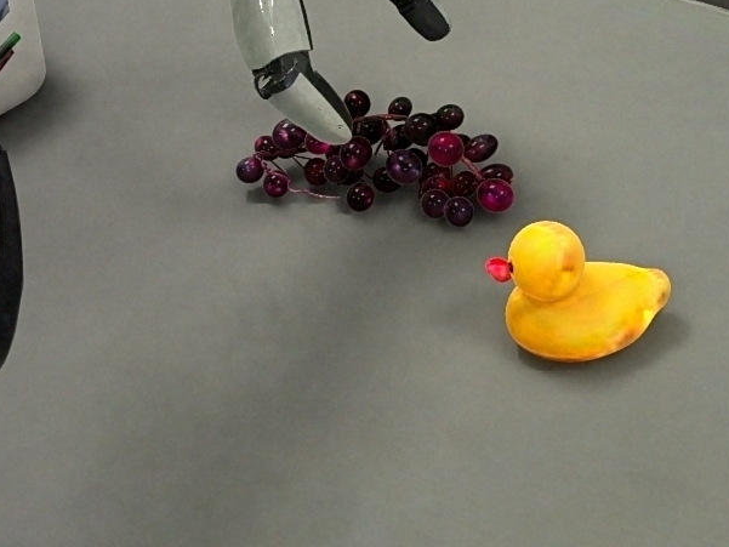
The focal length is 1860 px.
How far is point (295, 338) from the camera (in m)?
0.992
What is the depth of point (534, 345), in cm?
94.1
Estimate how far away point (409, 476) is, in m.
0.903
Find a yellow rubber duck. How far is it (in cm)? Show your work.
Location: (597, 302)
Opposite edges: (487, 261), (642, 333)
Apparent size = √((642 − 487)² + (333 − 261)²) = 171 px
Physical size ≈ 8.7 cm
Depth = focal length × physical size ÷ apparent size = 1860 × 8.7 ÷ 171 = 94.6 cm
